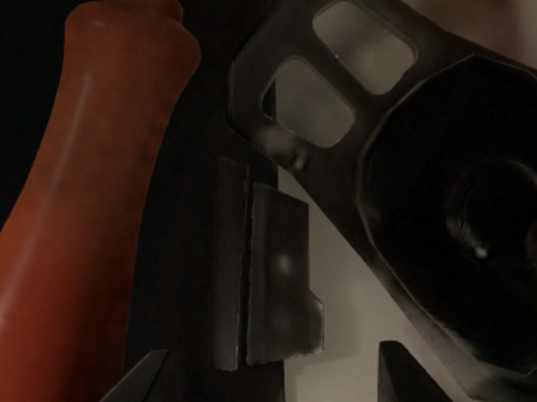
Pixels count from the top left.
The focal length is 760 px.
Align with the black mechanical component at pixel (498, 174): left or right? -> right
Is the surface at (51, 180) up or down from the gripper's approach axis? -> up
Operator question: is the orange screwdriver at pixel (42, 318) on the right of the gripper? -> No.
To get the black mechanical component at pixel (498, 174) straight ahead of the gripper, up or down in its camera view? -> up
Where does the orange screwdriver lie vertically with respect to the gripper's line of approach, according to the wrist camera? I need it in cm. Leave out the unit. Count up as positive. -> 0.8
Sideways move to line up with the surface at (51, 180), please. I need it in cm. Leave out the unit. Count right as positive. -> -3.5
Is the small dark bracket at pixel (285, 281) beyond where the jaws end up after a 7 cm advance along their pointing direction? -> No.
